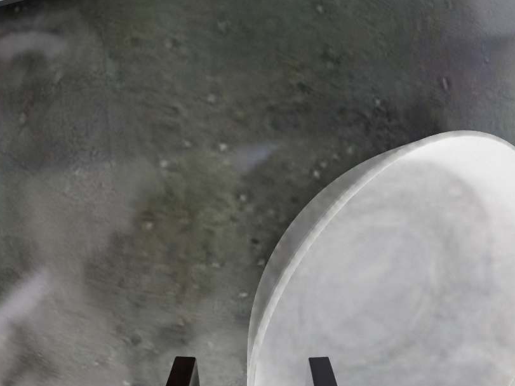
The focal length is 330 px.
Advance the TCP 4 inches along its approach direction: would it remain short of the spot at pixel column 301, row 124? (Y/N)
N
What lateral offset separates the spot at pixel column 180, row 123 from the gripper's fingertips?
left: 1.3 inches
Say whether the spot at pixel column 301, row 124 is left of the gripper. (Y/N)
N
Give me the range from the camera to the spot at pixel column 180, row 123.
5.5 inches
